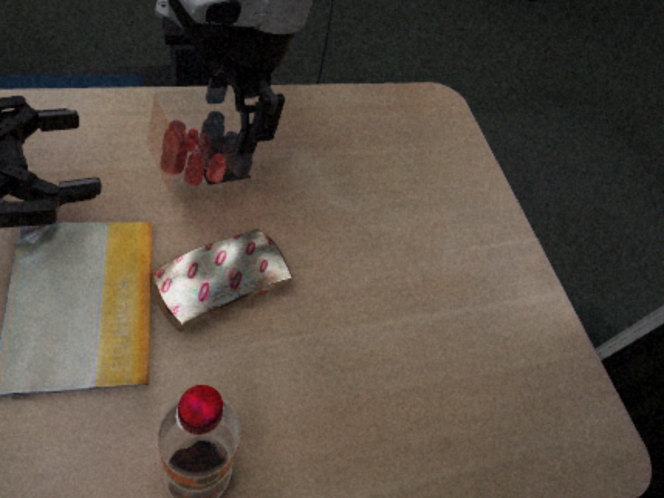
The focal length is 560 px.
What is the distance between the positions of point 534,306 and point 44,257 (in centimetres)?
63.1

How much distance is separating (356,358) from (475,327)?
17.3 centimetres

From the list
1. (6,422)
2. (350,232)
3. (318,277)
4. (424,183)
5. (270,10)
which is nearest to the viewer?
(270,10)

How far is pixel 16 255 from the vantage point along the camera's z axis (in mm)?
654

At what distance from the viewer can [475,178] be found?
88.7 cm

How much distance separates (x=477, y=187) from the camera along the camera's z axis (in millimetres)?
877

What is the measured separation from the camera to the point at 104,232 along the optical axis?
2.275 ft

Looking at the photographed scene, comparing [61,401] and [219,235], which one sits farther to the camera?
[219,235]

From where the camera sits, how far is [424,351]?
27.78 inches

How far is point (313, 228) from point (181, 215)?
0.174 meters

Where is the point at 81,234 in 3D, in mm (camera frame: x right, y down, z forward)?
(-303, -18, 686)

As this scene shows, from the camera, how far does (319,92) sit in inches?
36.10

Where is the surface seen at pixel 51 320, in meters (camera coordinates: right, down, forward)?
(-0.305, 0.078, 0.623)

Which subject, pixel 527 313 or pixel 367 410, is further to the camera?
pixel 527 313

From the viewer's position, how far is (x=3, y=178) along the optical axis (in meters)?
0.530

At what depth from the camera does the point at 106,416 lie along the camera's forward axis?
590 mm

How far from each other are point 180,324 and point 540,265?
51.6 centimetres
